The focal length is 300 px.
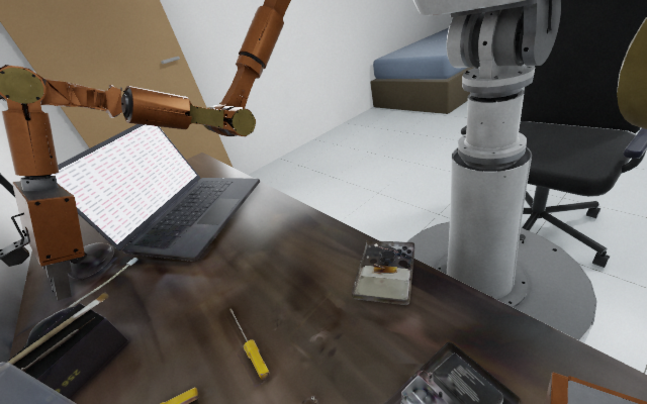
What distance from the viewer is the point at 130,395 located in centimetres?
40.9

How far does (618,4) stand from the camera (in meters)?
1.049

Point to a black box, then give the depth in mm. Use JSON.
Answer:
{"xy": [72, 376], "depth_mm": 424}

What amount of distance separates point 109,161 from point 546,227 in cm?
177.1

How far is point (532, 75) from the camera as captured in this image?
21.75 inches

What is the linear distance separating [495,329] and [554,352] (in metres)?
0.059

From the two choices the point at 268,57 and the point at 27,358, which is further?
the point at 268,57

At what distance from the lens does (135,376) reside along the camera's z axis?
0.432 meters

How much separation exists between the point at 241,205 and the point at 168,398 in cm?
45.0

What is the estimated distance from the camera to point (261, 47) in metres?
0.662

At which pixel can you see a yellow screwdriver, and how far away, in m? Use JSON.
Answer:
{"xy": [248, 347], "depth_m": 0.411}

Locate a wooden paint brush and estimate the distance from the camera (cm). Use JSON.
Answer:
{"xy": [17, 358], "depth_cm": 42.2}

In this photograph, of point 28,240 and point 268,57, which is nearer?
point 28,240

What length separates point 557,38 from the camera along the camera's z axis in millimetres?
1215

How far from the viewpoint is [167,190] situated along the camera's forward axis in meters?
0.811

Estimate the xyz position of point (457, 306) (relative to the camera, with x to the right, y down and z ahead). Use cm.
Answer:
(18.4, 14.4, 41.0)

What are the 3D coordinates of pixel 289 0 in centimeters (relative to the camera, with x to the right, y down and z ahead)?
(-8.0, -47.4, 70.1)

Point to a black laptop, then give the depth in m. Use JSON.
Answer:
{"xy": [137, 177], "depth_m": 0.752}

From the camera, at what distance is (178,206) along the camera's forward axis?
0.792 meters

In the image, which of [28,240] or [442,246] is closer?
[28,240]

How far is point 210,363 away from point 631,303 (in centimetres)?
143.6
